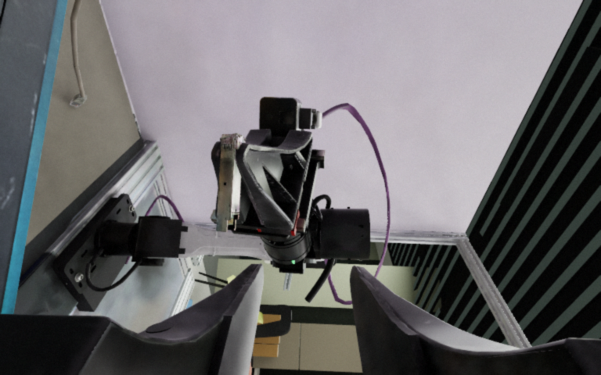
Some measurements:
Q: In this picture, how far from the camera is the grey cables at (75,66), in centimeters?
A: Maybe 40.0 cm.
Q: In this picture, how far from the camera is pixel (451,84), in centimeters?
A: Maybe 69.5 cm.
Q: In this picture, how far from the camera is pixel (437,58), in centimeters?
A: Maybe 66.2 cm.
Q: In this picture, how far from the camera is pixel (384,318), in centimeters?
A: Maybe 9.0 cm.
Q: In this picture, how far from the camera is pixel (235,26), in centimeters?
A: Maybe 63.4 cm.
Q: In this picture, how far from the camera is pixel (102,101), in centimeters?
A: Maybe 57.1 cm.
